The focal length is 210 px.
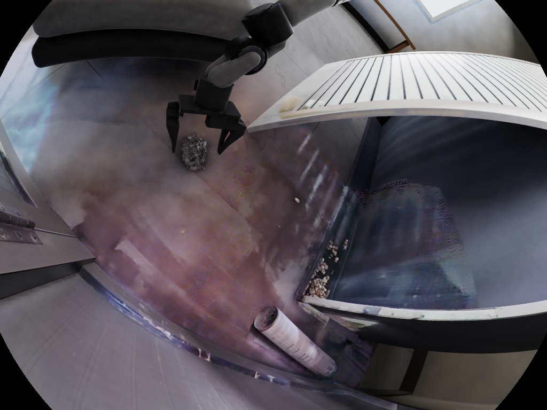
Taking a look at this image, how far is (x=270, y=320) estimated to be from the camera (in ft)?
1.34

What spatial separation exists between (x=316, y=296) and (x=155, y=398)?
1.457 feet

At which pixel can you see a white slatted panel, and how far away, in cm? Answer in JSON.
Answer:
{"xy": [375, 78], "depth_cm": 41.6}

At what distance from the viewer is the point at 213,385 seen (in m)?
0.17

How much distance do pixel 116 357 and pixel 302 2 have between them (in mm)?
475

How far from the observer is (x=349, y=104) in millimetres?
338

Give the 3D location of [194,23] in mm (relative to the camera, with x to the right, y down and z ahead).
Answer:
(-146, -334, 260)

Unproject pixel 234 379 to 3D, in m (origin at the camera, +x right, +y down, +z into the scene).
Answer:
(-0.056, 0.251, 0.222)

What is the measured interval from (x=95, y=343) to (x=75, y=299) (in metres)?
0.06

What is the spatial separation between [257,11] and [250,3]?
0.627 feet

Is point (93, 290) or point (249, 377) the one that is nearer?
point (93, 290)

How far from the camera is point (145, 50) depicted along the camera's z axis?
0.891 ft

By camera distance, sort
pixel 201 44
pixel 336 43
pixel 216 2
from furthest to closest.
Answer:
pixel 336 43
pixel 201 44
pixel 216 2

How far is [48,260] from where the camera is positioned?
0.318 ft

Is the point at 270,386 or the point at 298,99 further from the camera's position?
the point at 298,99

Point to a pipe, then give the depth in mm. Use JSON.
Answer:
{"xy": [294, 343], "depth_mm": 362}

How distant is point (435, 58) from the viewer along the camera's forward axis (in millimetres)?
422

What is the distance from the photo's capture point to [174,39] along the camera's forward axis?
281 mm

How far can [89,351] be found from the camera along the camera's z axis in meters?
0.08
